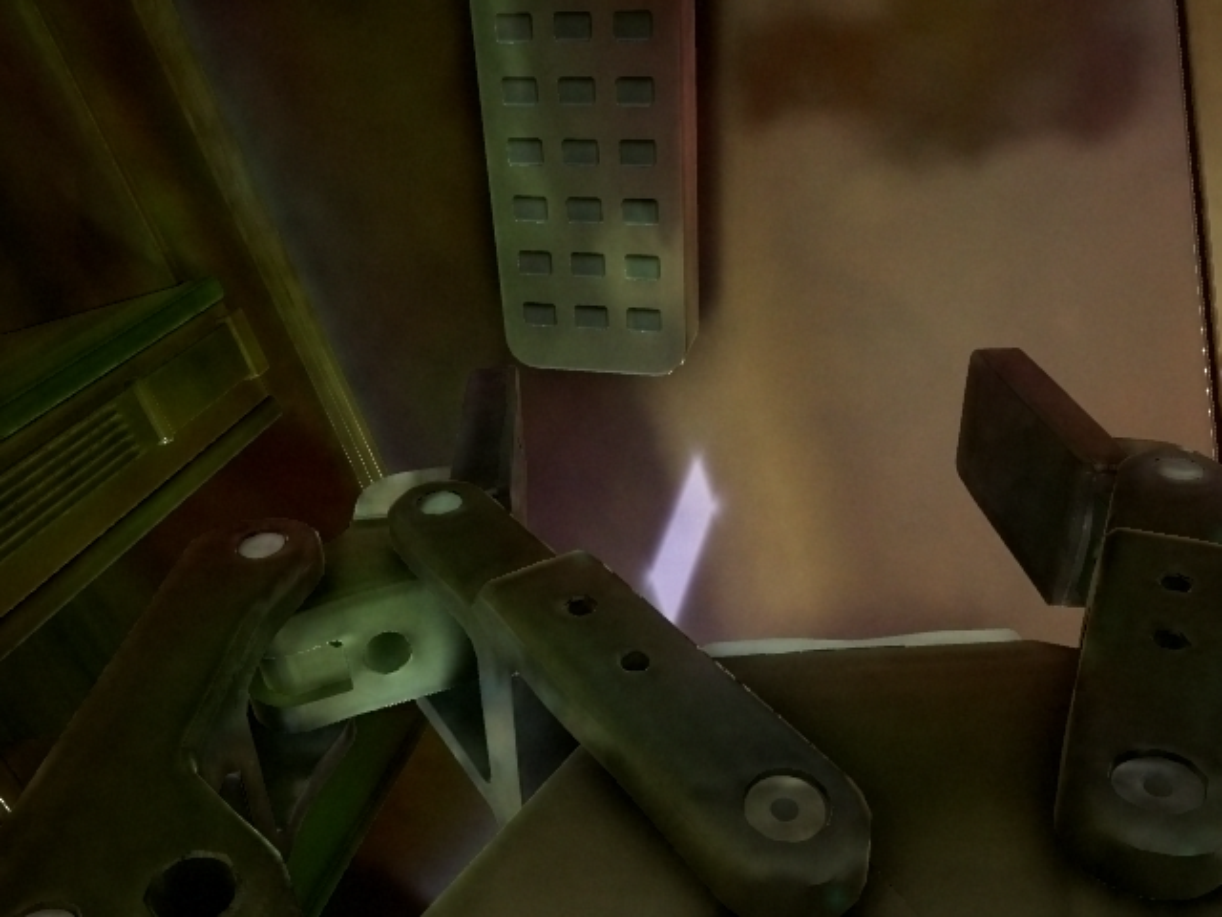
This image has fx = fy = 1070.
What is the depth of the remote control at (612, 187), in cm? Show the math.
Real size ≈ 4.7 cm
Edge pixels: (491, 189), (696, 186)
Size in the image = √((696 - 491)² + (189 - 186)²) = 205 px
Distance = focal length × real size / size in the image = 1070 × 4.7 / 205 = 24.5 cm
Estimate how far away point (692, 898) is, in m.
0.073
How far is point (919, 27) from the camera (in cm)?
22.6
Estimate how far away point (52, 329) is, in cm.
30.2
